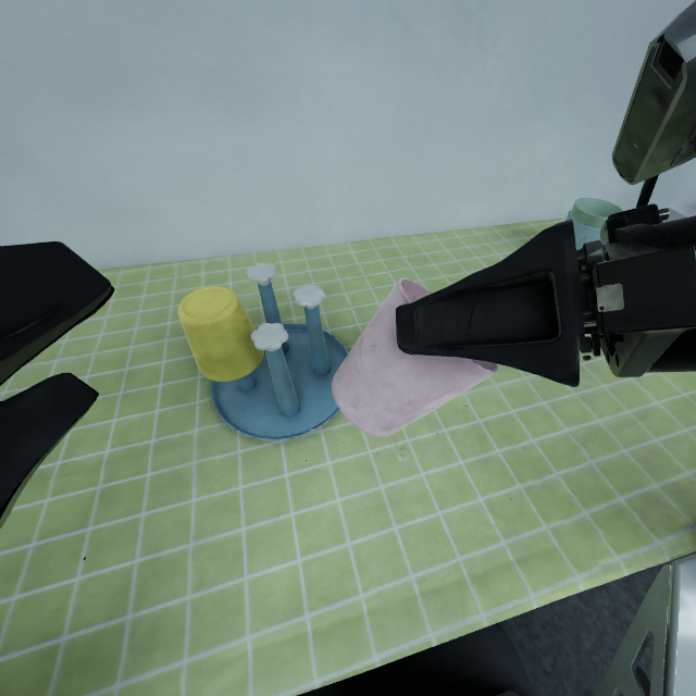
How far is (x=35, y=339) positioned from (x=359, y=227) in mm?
589

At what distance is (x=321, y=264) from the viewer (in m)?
0.572

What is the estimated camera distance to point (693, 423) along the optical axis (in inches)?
14.52

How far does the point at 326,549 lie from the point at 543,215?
0.790m

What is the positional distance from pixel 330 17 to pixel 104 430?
1.897 feet

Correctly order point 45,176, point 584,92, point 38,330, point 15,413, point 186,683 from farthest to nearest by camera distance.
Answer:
1. point 584,92
2. point 45,176
3. point 186,683
4. point 15,413
5. point 38,330

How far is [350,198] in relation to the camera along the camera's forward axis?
1.831ft

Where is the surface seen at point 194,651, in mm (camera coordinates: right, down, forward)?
(-120, 238, 235)

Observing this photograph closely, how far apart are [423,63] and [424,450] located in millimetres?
538

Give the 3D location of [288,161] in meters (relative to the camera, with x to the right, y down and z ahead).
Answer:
(-0.097, -0.304, 0.490)

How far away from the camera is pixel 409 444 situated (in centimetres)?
34.7

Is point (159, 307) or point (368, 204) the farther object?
point (368, 204)

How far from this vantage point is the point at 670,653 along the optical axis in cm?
25.5

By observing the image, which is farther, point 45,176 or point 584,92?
point 584,92

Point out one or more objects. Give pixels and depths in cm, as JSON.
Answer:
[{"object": "blue cup stand", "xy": [291, 358], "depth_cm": 42.1}, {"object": "yellow cup", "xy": [218, 310], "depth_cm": 28.6}]

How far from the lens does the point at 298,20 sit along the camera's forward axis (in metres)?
0.376

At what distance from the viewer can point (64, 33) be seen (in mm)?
343

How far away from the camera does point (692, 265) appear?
72mm
